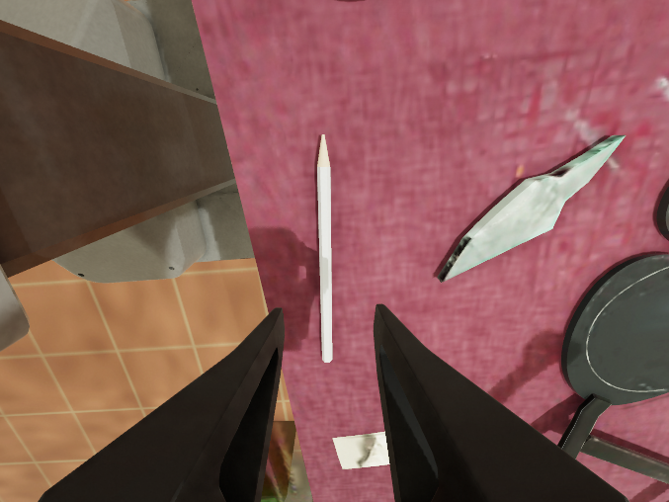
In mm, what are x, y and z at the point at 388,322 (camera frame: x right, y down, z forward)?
(17, 23, 90)

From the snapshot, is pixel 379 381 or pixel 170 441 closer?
pixel 170 441

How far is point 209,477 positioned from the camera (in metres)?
0.050

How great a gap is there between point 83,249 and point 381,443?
1.841 feet

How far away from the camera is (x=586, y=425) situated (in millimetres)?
185

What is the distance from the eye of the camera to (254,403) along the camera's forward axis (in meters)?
0.091

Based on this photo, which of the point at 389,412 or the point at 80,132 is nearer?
the point at 389,412

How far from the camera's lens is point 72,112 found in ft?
0.557

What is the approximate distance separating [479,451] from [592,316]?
17.2 cm

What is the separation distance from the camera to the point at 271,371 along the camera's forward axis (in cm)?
9.8

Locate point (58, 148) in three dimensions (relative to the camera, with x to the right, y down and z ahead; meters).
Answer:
(-0.158, -0.058, 0.159)

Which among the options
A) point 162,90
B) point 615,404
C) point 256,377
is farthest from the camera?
point 162,90

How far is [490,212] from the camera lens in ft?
0.473

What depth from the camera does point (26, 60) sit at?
0.476ft

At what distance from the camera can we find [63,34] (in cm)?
37.7

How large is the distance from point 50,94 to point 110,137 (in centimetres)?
4.2

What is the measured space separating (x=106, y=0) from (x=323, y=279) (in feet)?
1.825
